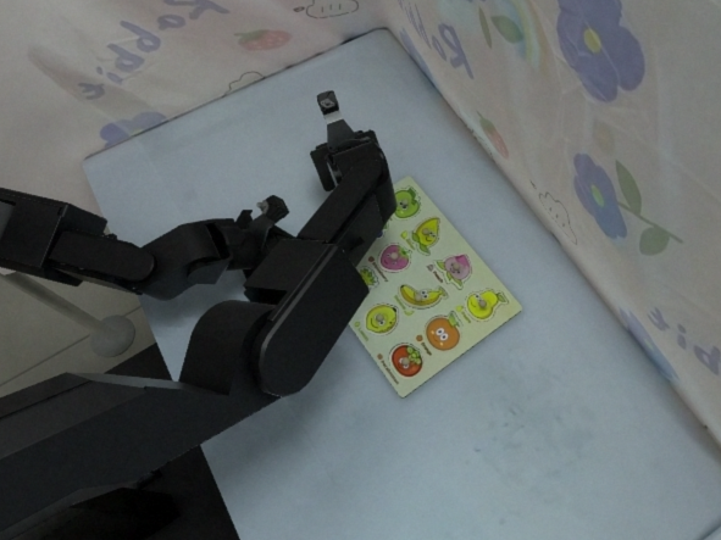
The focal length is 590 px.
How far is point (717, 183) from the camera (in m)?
0.465
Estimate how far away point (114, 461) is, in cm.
47.6
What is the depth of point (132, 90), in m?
0.927
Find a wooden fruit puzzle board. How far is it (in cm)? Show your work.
Pixel: (437, 343)
Endpoints: (350, 327), (465, 241)
Span in the image = √((465 - 350)² + (327 - 241)²) = 144 px
Real span ≈ 22.3 cm
Distance from the camera = focal length · real span / span in the image = 590 · 22.3 / 144 = 91.4 cm
